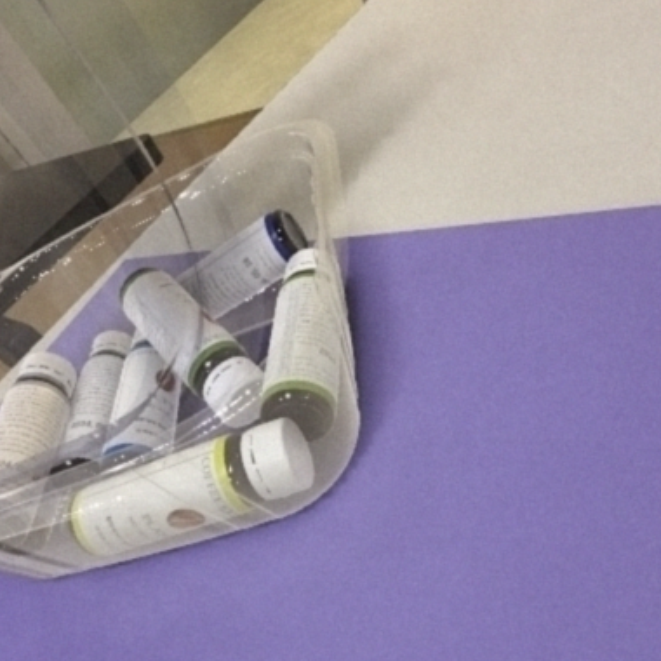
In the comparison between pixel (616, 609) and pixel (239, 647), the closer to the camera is pixel (616, 609).
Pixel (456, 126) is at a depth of 0.29 m.
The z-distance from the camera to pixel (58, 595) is 0.17 m.
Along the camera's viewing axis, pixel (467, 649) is 0.11 m out.
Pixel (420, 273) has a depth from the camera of 0.22 m.
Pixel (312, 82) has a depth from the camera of 0.44 m.
